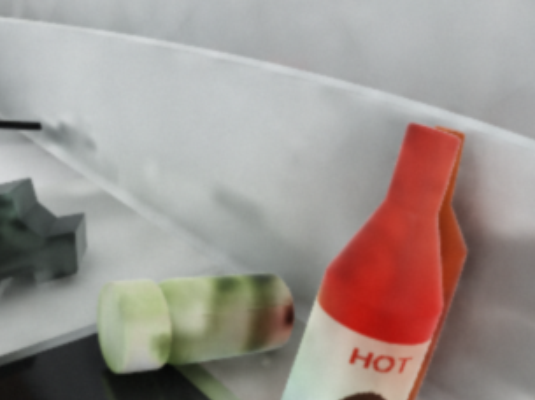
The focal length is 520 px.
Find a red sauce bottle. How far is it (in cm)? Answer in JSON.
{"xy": [342, 388], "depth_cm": 13.1}
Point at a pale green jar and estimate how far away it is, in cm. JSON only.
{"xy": [207, 314], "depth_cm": 17.5}
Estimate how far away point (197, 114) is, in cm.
25.9
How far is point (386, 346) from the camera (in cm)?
12.5
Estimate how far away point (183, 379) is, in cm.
18.1
